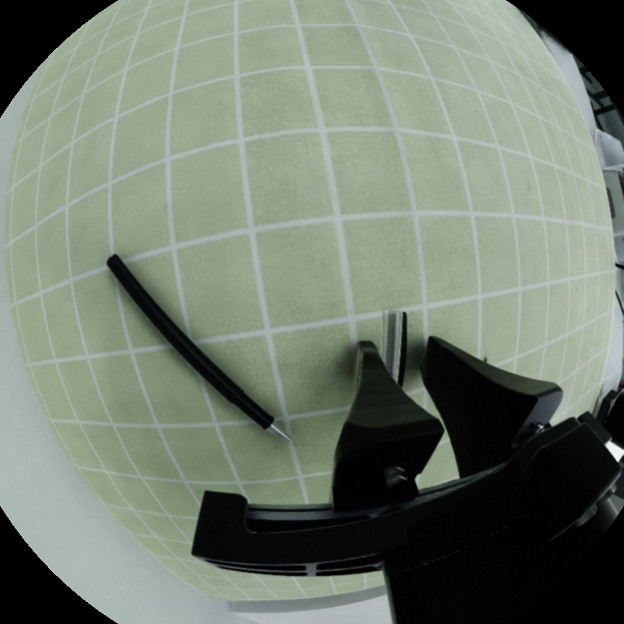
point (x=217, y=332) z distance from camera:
11.5 cm
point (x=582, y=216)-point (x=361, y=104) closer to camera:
Point (x=361, y=104)
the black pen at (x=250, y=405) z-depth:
11.4 cm
